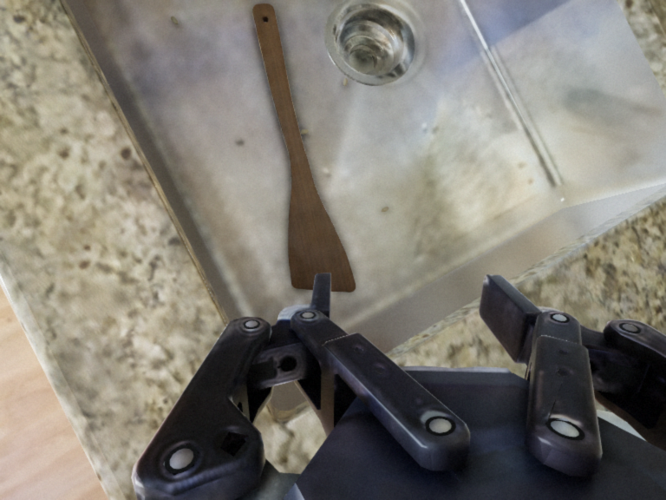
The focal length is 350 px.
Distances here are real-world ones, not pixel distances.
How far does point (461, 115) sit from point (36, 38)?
40.6cm

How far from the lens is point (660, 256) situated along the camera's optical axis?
0.259 m

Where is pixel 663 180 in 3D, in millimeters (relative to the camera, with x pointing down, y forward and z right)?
(-65, 326, 310)

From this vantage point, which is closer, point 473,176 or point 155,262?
point 155,262

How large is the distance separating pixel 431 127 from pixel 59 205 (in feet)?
1.239

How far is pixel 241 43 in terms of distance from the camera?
390mm

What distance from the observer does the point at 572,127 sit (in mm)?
388

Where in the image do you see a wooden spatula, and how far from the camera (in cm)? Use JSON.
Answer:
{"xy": [316, 226], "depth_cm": 37.6}

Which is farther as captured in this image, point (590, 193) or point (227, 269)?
point (590, 193)

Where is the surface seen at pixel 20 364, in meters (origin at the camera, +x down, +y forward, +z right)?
(0.302, 0.922, -0.829)

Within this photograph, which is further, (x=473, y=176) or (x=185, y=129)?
(x=473, y=176)

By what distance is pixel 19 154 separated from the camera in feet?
0.620

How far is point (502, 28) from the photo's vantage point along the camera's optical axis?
409 millimetres

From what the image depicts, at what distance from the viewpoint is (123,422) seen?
187 millimetres

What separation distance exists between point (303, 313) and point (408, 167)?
0.334 m

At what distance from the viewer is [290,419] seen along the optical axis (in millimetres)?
205

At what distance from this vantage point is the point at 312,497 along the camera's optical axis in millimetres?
62

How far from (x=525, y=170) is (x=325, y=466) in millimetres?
469
